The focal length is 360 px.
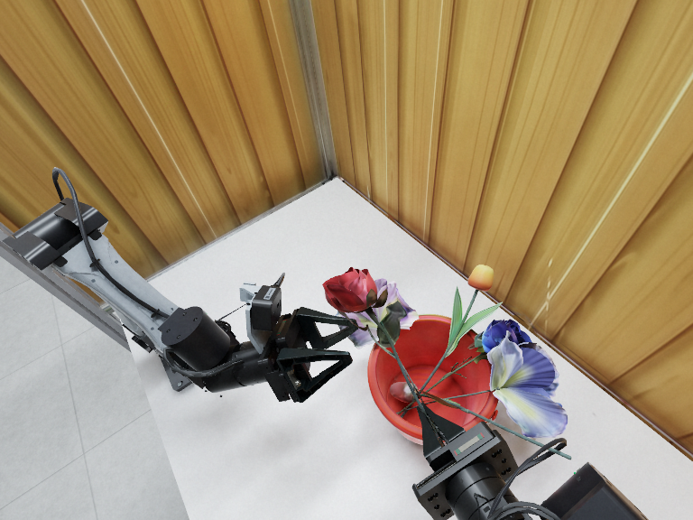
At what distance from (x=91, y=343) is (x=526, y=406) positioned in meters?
1.956

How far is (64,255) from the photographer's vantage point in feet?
1.399

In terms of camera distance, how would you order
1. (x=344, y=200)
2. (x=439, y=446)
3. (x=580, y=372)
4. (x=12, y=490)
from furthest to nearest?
1. (x=12, y=490)
2. (x=344, y=200)
3. (x=580, y=372)
4. (x=439, y=446)

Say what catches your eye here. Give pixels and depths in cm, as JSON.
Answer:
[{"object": "blue rose", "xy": [482, 341], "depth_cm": 53.1}, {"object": "red rose", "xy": [346, 286], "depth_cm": 37.7}, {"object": "blue purple iris", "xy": [518, 366], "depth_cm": 45.7}, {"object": "orange tulip", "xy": [484, 277], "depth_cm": 55.0}]

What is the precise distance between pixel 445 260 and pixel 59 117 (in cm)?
86.3

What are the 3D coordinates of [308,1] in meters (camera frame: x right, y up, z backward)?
(-0.084, 0.569, -0.791)

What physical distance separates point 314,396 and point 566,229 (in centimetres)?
53.1

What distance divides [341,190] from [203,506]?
816 millimetres

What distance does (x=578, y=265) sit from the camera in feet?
1.888

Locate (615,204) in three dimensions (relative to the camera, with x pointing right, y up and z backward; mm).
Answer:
(356, 73, -475)

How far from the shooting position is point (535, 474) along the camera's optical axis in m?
0.584

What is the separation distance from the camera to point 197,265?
95.2 cm

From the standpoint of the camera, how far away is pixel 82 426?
1491mm

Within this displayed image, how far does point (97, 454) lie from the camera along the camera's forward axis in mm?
1414

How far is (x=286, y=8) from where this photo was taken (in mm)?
805

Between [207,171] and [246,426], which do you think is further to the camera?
[207,171]

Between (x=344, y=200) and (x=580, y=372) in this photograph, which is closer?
(x=580, y=372)

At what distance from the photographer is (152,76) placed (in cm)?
73.1
